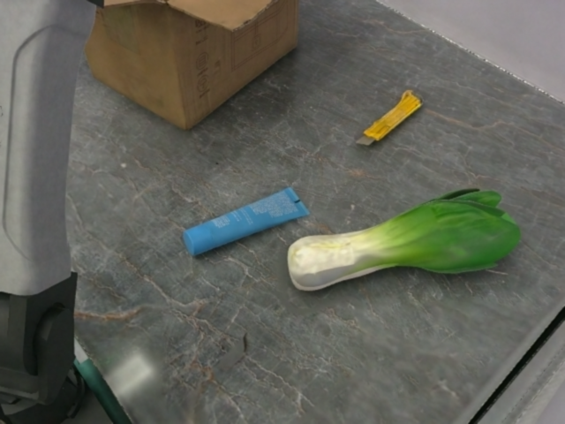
For the yellow utility knife located at [392, 117] versus the surface at [452, 405], the deeper object is the yellow utility knife located at [392, 117].
The distance between the camera and the surface at [287, 366] comes out to 0.481 metres.
Looking through the camera, the surface at [488, 281] is about 0.548 metres away.
Comparing the surface at [433, 234] and the surface at [522, 199], the smaller distance from the camera belongs to the surface at [433, 234].
